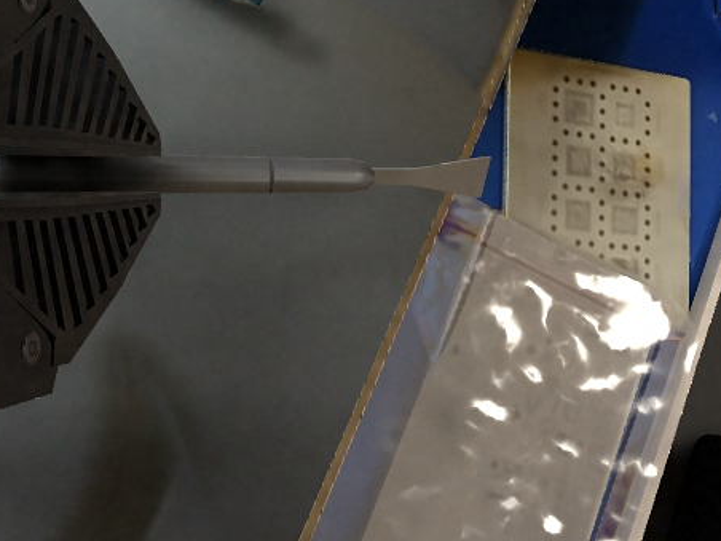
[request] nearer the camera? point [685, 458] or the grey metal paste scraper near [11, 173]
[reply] The grey metal paste scraper near [11, 173]
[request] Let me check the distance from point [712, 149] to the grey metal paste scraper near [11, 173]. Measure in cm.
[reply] Approx. 28.2 centimetres
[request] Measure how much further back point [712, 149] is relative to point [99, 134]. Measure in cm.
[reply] Approx. 21.7 centimetres
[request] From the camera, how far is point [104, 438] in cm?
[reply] Approx. 24.9 centimetres
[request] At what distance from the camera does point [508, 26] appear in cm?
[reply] Approx. 28.9 centimetres
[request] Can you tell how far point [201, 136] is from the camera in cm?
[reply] Approx. 26.1 centimetres
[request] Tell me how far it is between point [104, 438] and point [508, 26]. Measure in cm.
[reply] Approx. 14.8 centimetres
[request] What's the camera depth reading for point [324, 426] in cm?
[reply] Approx. 26.4 centimetres
